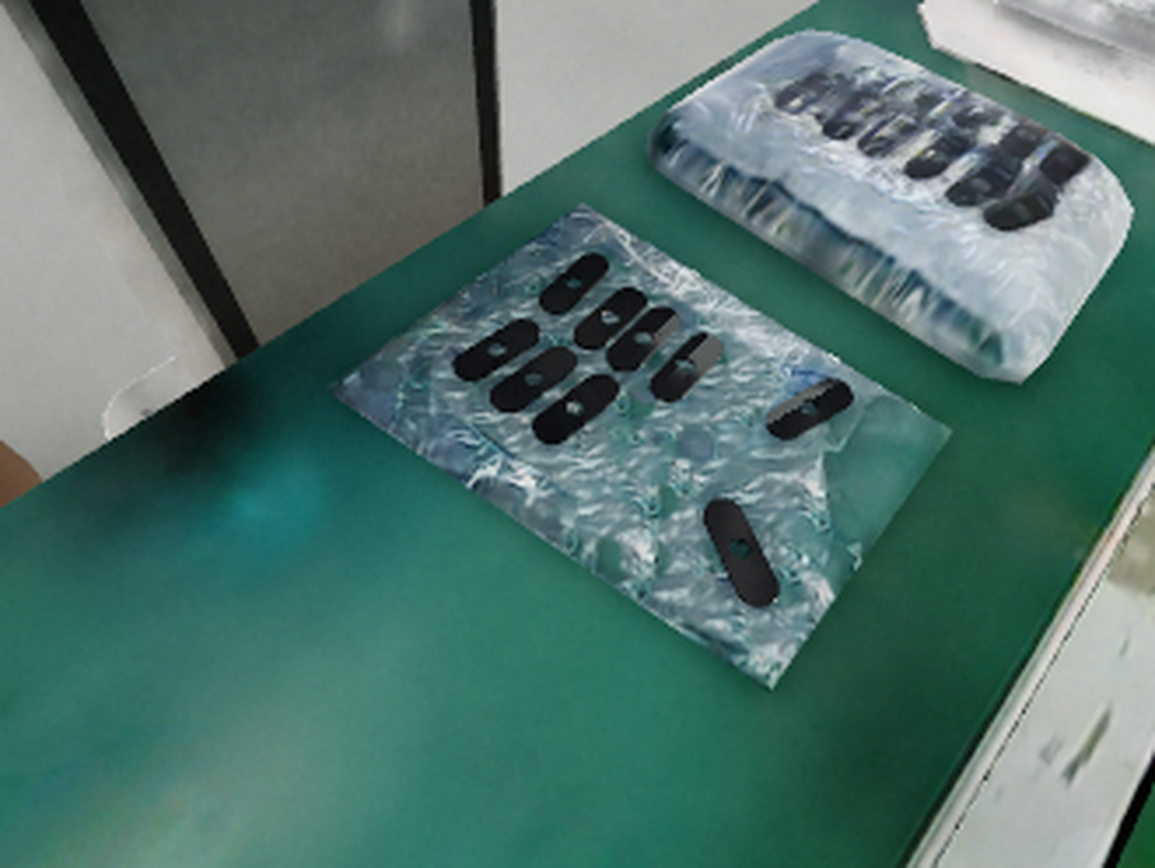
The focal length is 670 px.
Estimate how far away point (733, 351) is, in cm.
28.8
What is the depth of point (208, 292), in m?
0.344
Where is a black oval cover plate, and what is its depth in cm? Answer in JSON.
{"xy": [754, 579], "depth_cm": 23.2}
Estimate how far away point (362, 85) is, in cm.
33.7
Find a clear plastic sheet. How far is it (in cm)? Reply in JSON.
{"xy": [610, 484], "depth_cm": 25.3}
